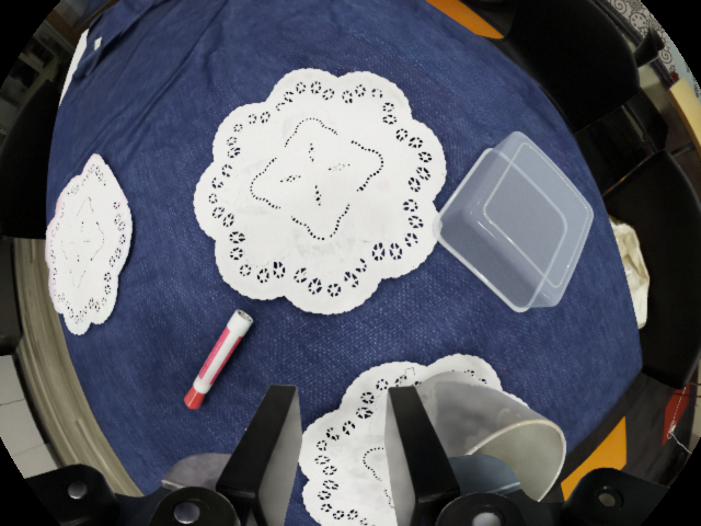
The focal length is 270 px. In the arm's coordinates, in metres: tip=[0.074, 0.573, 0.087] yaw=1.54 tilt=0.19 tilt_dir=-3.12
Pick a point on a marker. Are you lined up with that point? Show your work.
Marker: at (210, 365)
Spot straight below the gripper: (350, 331)
Error right in the image: about -0.126 m
Error up in the image: about -0.035 m
Image right, in the arm's axes = (cos(yaw), sin(yaw)) = (cos(1.54), sin(1.54)) = (0.031, 1.000)
Image up, in the arm's axes = (-sin(yaw), cos(yaw)) = (-1.000, 0.031)
Move = error right * image right + error up * image up = -0.126 * (0.031, 1.000) + (-0.035) * (-1.000, 0.031) = (0.031, -0.127) m
Target = tip + move = (0.074, 0.573) + (0.031, -0.127) = (0.105, 0.446) m
Length of the move = sqrt(0.031^2 + (-0.127)^2) = 0.131 m
Lined up (within 0.02 m)? 0.131 >= 0.02, so no
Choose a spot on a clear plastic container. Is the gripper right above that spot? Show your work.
Clear plastic container: at (509, 195)
Spot straight below the gripper: (350, 331)
Error right in the image: about 0.126 m
Error up in the image: about 0.107 m
Image right, in the arm's axes = (cos(yaw), sin(yaw)) = (cos(1.54), sin(1.54)) = (0.031, 1.000)
Image up, in the arm's axes = (-sin(yaw), cos(yaw)) = (-1.000, 0.031)
Move = error right * image right + error up * image up = 0.126 * (0.031, 1.000) + 0.107 * (-1.000, 0.031) = (-0.103, 0.129) m
Target = tip + move = (0.074, 0.573) + (-0.103, 0.129) = (-0.029, 0.702) m
Length of the move = sqrt((-0.103)^2 + 0.129^2) = 0.165 m
Lined up (within 0.02 m)? 0.165 >= 0.02, so no
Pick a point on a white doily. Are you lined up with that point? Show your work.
White doily: at (352, 468)
Spot straight below the gripper: (350, 331)
Error right in the image: about 0.002 m
Error up in the image: about -0.140 m
Image right, in the arm's axes = (cos(yaw), sin(yaw)) = (cos(1.54), sin(1.54)) = (0.031, 1.000)
Image up, in the arm's axes = (-sin(yaw), cos(yaw)) = (-1.000, 0.031)
Move = error right * image right + error up * image up = 0.002 * (0.031, 1.000) + (-0.140) * (-1.000, 0.031) = (0.140, -0.002) m
Target = tip + move = (0.074, 0.573) + (0.140, -0.002) = (0.214, 0.571) m
Length of the move = sqrt(0.140^2 + (-0.002)^2) = 0.140 m
Lined up (within 0.02 m)? 0.140 >= 0.02, so no
